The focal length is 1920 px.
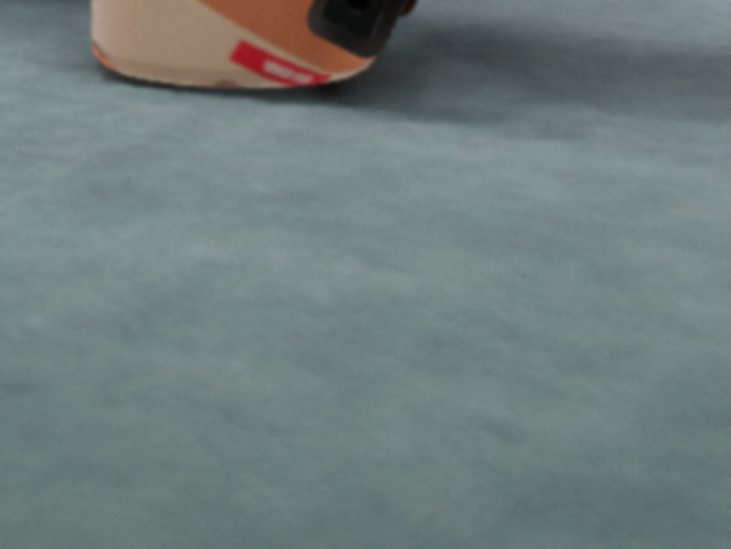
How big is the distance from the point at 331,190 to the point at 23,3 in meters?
0.261

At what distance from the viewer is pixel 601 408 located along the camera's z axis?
0.979 ft

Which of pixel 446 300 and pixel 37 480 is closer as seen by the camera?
pixel 37 480

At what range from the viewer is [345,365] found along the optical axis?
1.025 feet

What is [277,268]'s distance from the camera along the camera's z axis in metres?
0.362

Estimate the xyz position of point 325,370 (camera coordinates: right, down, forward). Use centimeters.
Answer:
(-0.7, 1.5, 31.0)

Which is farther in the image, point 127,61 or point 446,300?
point 127,61

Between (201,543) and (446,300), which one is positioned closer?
(201,543)

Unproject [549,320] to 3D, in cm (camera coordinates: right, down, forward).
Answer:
(3.2, 0.8, 33.8)

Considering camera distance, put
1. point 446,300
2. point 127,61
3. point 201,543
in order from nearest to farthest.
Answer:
point 201,543 < point 446,300 < point 127,61

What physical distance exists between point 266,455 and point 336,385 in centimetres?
3.1

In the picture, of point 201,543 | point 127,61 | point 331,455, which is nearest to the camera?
point 201,543

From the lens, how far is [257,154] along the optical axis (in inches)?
17.68

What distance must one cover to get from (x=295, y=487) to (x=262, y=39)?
26.1 cm

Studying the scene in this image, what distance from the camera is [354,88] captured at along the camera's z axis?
526 millimetres

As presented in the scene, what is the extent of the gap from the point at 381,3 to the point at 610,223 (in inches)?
4.74

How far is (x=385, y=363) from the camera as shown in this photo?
0.314 m

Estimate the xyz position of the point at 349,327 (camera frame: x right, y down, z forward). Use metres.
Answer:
(-0.003, 0.009, 0.331)

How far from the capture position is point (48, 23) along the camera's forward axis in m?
0.609

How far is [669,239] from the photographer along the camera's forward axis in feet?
1.283

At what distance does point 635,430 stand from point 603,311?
2.25 inches

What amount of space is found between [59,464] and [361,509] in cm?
4.4

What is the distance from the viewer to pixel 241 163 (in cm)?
44.0
